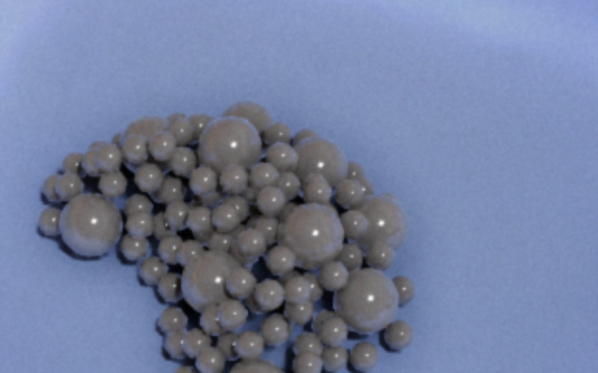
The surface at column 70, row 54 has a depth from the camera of 0.332 meters.
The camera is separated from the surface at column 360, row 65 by 0.330 meters.
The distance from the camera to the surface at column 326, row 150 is 0.308 meters.
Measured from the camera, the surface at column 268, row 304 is 0.291 meters away.
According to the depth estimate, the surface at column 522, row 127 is 0.324 meters from the camera.
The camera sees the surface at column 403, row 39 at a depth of 0.333 meters.
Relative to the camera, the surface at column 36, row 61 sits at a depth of 0.331 meters.
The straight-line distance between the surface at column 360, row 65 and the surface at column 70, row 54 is 0.041 meters.
